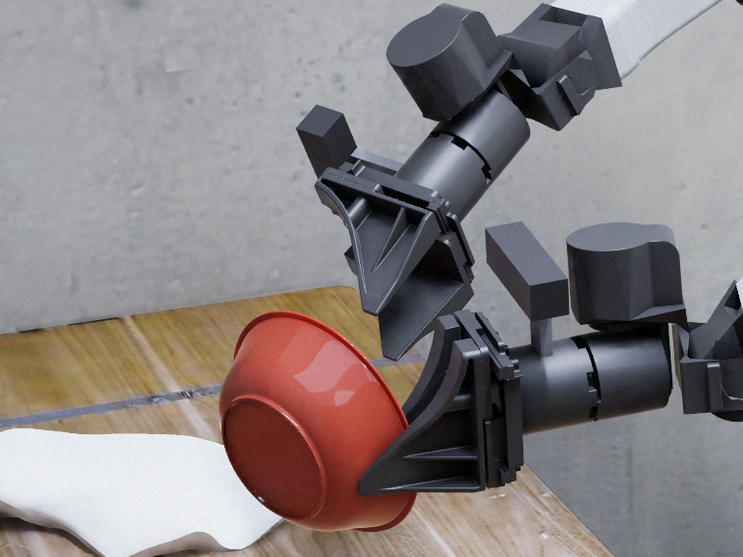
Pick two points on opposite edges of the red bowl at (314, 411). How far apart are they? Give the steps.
Actual size: about 14.3 cm
Edge pixels: (301, 314), (326, 530)
Apparent size = sqrt((326 - 301)^2 + (530 - 314)^2) = 217 px
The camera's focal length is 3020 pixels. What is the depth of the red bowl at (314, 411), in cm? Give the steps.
Distance from the camera = focal length * actual size / apparent size = 3020 * 14.3 / 217 = 199.0 cm
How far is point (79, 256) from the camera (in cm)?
275.0
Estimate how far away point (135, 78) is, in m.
2.718
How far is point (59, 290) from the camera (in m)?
2.753
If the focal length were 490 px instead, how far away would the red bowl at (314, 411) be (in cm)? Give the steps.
Distance from the camera = focal length * actual size / apparent size = 490 * 14.3 / 217 = 32.3 cm
